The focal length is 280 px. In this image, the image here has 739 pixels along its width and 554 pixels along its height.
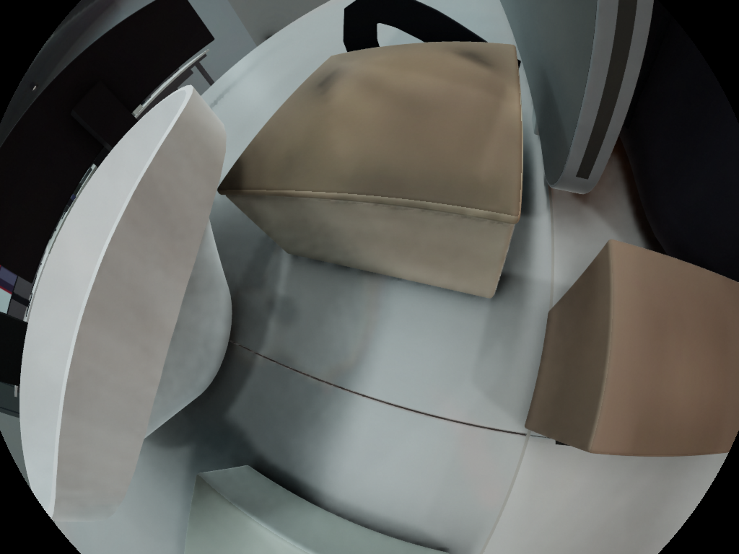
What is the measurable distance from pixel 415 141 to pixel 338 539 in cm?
15.3

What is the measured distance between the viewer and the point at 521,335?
4.39 inches

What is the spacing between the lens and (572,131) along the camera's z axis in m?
0.070

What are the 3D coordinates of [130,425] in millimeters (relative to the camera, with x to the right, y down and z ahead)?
(-60, 37, 43)

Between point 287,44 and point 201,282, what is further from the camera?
point 287,44

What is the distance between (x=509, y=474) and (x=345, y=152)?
147mm

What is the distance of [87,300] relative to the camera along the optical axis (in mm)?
35

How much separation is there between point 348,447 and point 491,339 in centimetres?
8.4

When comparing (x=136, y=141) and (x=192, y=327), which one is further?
(x=136, y=141)

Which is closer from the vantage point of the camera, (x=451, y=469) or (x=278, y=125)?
(x=451, y=469)

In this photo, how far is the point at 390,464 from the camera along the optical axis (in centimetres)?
10.5

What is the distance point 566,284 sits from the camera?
11.2cm

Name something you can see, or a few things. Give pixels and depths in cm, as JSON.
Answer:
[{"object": "large tan box", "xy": [455, 151], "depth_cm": 7.6}, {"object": "white container", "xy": [134, 276], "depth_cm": 4.7}]

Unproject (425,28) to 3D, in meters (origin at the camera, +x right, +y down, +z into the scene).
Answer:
(0.036, -0.160, 0.124)

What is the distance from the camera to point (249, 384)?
14.2 cm

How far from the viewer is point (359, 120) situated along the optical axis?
0.098 meters

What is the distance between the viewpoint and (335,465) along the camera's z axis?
0.363ft
